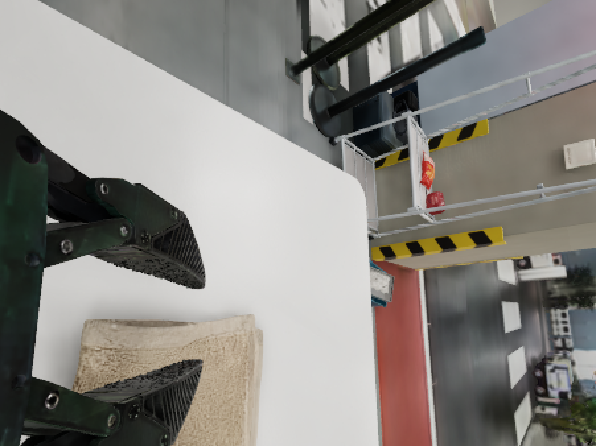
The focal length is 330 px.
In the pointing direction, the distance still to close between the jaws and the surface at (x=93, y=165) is 29 mm.
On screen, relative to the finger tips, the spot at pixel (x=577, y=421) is lower.
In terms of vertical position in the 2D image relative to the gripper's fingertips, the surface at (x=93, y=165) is further up.
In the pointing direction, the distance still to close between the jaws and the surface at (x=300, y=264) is 225 mm.
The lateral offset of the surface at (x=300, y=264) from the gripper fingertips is 27 mm right.
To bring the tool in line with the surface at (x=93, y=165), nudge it left.
